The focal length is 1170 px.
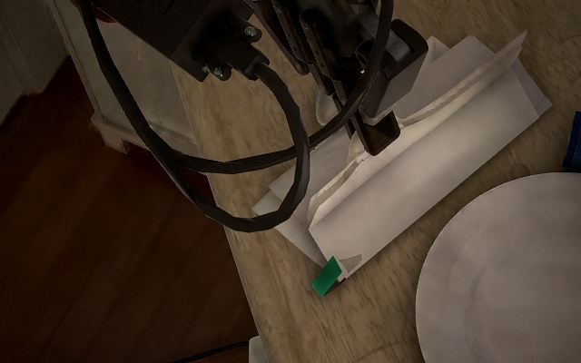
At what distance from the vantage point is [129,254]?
1702 mm

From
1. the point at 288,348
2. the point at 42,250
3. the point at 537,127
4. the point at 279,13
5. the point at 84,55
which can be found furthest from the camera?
the point at 42,250

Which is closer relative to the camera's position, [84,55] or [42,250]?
[84,55]

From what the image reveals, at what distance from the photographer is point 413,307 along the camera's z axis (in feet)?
2.162

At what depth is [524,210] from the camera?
0.671m

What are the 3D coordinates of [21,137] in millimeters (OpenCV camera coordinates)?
(-417, -68, 1813)

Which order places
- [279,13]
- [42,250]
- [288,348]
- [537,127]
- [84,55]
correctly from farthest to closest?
[42,250] > [84,55] > [537,127] > [288,348] > [279,13]

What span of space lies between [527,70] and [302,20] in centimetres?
21.8

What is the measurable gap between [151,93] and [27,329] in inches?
15.18

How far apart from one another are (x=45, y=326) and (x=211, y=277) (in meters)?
0.245

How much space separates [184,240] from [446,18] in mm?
1006

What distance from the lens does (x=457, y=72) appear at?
727 mm

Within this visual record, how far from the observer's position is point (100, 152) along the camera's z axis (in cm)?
178.8

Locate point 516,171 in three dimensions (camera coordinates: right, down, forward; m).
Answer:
(0.135, -0.006, 0.695)

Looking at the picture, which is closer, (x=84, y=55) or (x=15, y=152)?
(x=84, y=55)

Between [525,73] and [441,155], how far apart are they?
3.02 inches

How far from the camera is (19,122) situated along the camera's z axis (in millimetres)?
1826

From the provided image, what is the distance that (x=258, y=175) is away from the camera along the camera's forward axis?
0.705 meters

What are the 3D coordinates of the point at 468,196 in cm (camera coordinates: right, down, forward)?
(10.5, 0.9, 69.0)

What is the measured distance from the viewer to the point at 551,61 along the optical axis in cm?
73.0

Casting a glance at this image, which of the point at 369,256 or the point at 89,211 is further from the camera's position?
the point at 89,211

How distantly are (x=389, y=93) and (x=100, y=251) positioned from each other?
119.8 centimetres

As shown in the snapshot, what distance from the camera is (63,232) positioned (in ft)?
5.669
